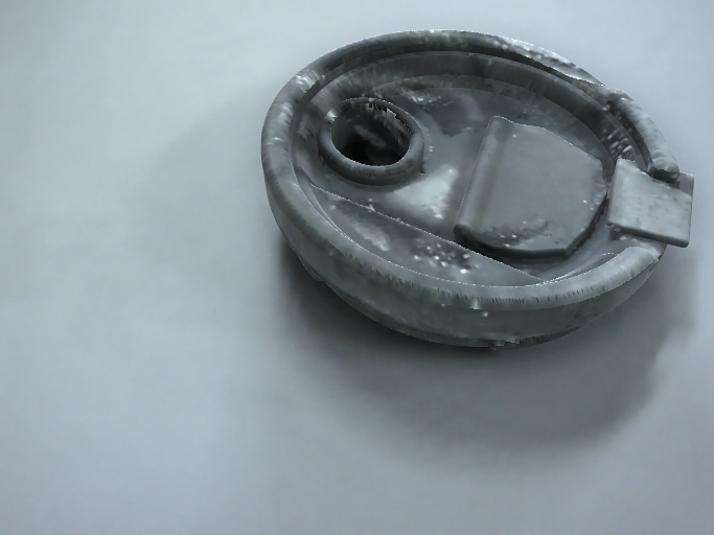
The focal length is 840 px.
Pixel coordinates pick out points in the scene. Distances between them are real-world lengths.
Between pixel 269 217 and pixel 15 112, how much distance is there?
78 mm

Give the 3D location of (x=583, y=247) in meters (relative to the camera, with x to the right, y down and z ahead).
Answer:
(0.046, -0.004, 0.172)

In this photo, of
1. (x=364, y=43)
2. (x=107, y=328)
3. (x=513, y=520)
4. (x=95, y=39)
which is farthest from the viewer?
(x=95, y=39)

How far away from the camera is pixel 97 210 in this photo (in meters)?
0.195

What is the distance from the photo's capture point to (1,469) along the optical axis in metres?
0.157

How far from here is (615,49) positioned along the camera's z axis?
22.5 centimetres

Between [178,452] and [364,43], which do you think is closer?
[178,452]

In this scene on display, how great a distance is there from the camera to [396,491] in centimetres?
15.4

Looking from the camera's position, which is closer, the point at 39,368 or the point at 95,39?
the point at 39,368

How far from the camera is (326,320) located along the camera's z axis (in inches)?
6.93

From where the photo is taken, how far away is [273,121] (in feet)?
0.581

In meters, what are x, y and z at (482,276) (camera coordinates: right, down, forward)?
(0.024, 0.002, 0.160)

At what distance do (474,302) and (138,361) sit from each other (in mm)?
71

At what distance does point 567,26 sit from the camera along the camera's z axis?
23.1 centimetres

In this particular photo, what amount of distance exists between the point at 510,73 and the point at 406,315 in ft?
0.253

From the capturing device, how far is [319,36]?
0.231 m

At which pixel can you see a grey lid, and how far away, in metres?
(442, 160), 0.187 metres

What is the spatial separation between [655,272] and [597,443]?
4.4 centimetres
